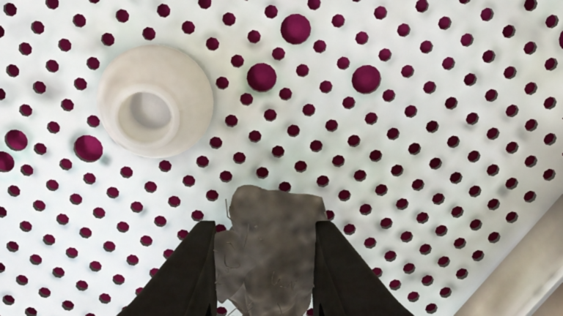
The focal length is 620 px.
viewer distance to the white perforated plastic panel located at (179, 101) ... 10.6 centimeters
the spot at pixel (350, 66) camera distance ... 11.6 centimeters
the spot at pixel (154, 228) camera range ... 12.6 centimeters
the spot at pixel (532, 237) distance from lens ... 12.5 centimeters
